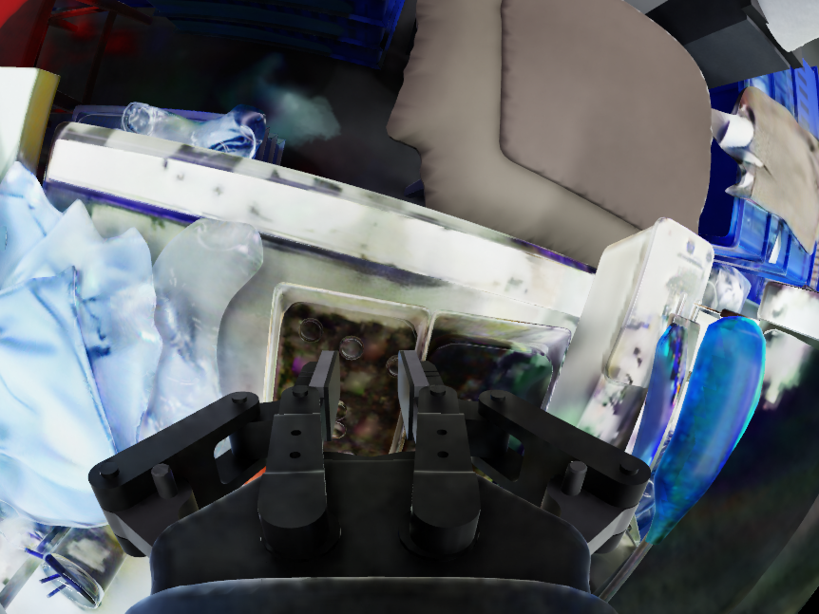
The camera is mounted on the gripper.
Am I supposed to move up or down in my camera frame to point at point [487, 166]?
up

For alignment with point [487, 166], what lateral step should the arm take?
5.4 in to the right

In the gripper frame, what is the left/right and up/down move toward point [613, 404]?
6.4 in to the right, 2.1 in down

To get the tool pointing straight at point [98, 523], which way do I go and by how much?
9.5 in to the left, 7.3 in down

Determine the axial distance between the fingertips and point [613, 404].
1.7 in

